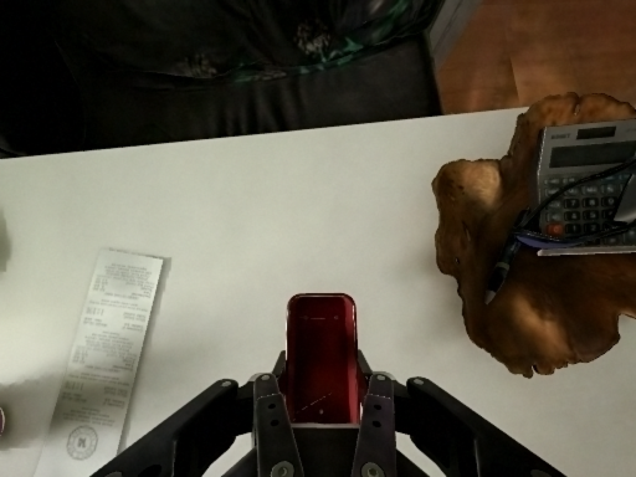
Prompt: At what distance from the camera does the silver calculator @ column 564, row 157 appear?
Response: approx. 21.2 centimeters

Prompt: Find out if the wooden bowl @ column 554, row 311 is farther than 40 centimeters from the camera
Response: nope

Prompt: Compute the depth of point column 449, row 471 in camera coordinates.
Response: approx. 7.8 centimeters

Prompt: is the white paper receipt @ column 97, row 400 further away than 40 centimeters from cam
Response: nope

